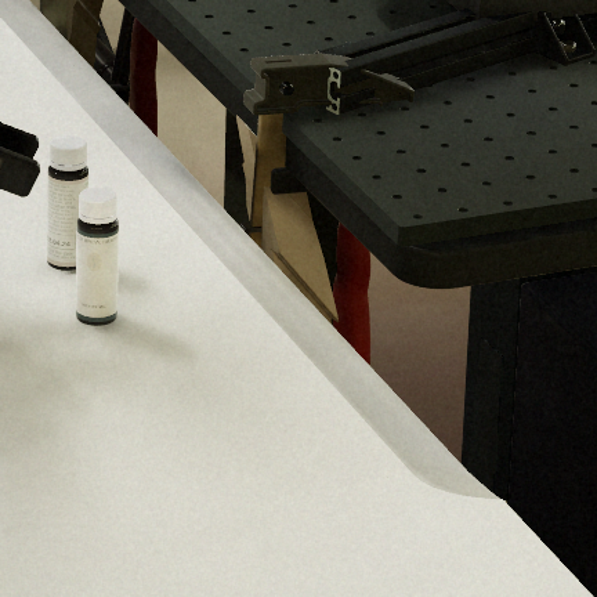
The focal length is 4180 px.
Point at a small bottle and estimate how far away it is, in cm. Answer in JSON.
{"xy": [102, 239], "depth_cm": 238.5}
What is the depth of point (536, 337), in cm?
308.6
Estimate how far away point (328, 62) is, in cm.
262.4
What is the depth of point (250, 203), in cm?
267.5
